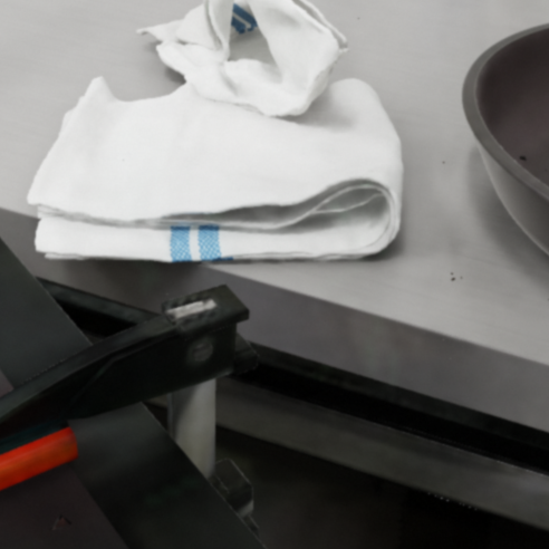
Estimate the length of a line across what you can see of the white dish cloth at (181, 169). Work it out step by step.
Real size ≈ 18.8 cm
Opposite edges: (39, 169), (403, 170)
Size in pixels = sqrt((403 - 39)^2 + (170 - 169)^2) = 364 px
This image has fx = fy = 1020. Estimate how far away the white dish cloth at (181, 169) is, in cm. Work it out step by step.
Distance from the camera = focal length * real size / size in pixels = 1020 * 18.8 / 364 = 52.7 cm
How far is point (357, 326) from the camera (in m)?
0.482
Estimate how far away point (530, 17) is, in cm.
81.7
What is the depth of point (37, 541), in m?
0.293
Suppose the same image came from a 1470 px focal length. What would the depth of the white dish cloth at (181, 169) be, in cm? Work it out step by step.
Distance from the camera = focal length * real size / size in pixels = 1470 * 18.8 / 364 = 75.9 cm
